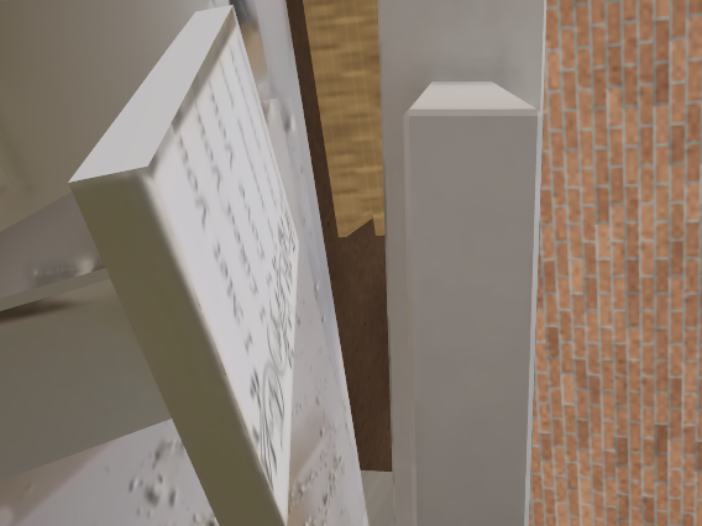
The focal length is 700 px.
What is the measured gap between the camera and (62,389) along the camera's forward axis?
0.215 meters

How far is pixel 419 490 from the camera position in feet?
0.348

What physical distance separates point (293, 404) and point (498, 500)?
31.8cm

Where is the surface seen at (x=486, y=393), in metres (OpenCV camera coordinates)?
(0.020, 0.019, 0.100)

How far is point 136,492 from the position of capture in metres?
0.296

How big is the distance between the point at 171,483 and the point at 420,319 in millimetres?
250

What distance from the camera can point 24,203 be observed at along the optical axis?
244mm

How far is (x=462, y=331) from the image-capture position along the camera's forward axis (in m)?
0.098

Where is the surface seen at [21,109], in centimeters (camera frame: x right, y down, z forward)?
(-10.5, -5.0, 24.5)

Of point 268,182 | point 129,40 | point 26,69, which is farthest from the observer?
point 268,182

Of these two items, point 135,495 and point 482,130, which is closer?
point 482,130

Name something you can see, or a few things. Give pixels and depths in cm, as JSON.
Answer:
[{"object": "small white plaque", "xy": [205, 229], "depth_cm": 19.4}]

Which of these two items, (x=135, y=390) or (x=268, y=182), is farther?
(x=268, y=182)

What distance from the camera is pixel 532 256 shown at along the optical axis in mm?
93

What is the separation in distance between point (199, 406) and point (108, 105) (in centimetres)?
14.3

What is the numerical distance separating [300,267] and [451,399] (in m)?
0.328

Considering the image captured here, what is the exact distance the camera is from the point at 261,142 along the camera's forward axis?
1.057 feet

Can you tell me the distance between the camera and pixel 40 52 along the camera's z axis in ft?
0.827
